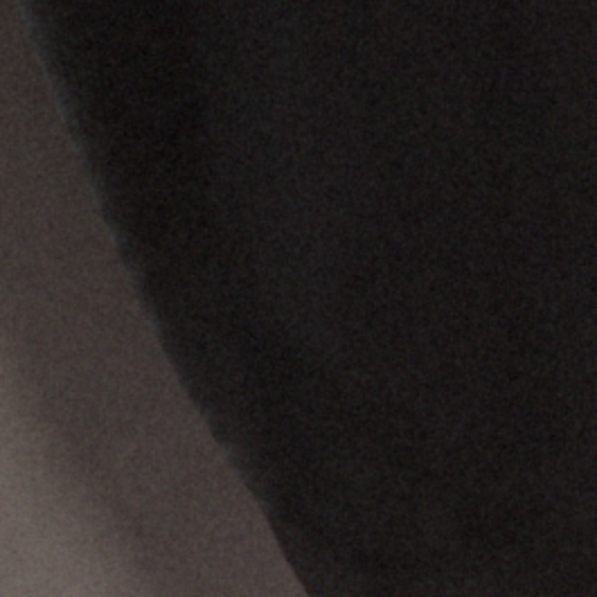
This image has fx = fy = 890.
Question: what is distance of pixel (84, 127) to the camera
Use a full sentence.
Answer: From the viewpoint of this photo, pixel (84, 127) is 129 mm away.

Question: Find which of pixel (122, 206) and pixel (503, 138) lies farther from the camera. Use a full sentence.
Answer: Of pixel (122, 206) and pixel (503, 138), the one with the larger depth is pixel (122, 206).

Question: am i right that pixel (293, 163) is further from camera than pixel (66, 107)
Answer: no

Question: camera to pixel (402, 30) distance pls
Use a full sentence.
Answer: Relative to the camera, pixel (402, 30) sits at a depth of 85 mm.

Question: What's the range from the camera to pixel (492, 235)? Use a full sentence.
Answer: The distance from the camera to pixel (492, 235) is 93 mm.

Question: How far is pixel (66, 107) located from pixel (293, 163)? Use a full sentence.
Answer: distance from pixel (66, 107) to pixel (293, 163) is roughly 48 mm

